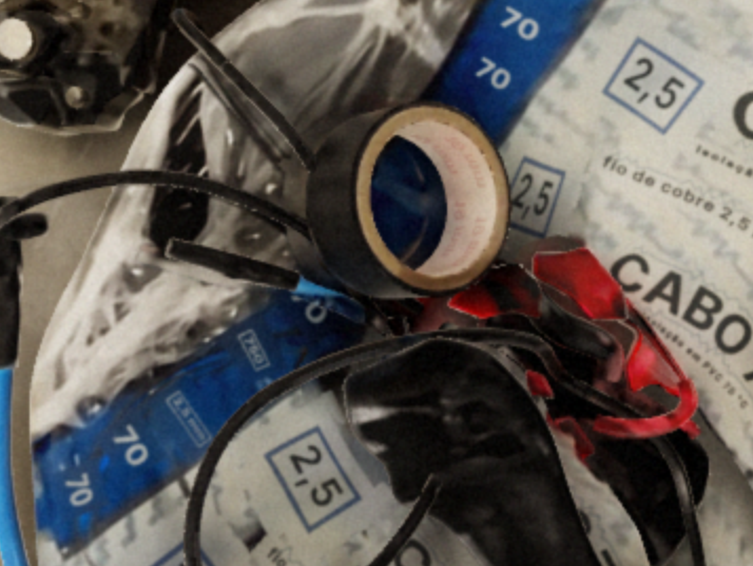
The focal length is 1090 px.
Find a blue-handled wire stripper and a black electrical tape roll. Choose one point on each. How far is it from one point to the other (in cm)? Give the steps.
Blue-handled wire stripper: pixel (87, 43), depth ≈ 26.0 cm
Black electrical tape roll: pixel (446, 271), depth ≈ 22.8 cm
Difference across the image ≈ 10.0 cm
Depth difference = 26.0 − 22.8 = 3.2 cm
Distance = √(difference across the image² + depth difference²) = √(10.0² + 3.2²) = 10.5 cm
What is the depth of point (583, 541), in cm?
20.6
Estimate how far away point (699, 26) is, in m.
0.241
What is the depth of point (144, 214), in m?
0.231
